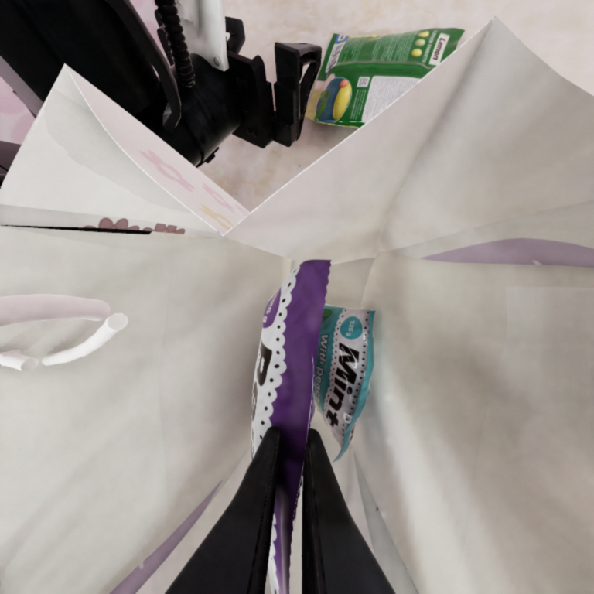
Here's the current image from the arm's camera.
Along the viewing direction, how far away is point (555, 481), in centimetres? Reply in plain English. Point (555, 481) appears at a camera distance of 6 cm.
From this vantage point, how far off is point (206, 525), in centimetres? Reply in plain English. The distance between the lens and point (206, 525) is 14 cm.
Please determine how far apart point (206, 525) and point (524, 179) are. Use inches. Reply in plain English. The segment joining point (206, 525) and point (524, 179) has a length of 9 in.
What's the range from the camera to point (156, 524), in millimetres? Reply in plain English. From where the picture was taken, point (156, 524) is about 110 mm away.
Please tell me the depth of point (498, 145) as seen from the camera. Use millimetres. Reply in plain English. From where the picture was taken, point (498, 145) is about 49 mm away.
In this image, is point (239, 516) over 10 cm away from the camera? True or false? False.
